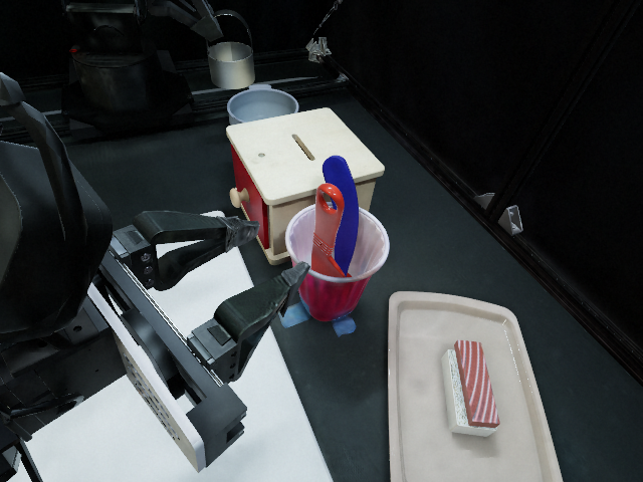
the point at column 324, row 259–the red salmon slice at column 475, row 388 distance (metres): 0.19
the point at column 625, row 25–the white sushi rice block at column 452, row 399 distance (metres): 0.38
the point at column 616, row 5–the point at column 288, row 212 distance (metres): 0.36
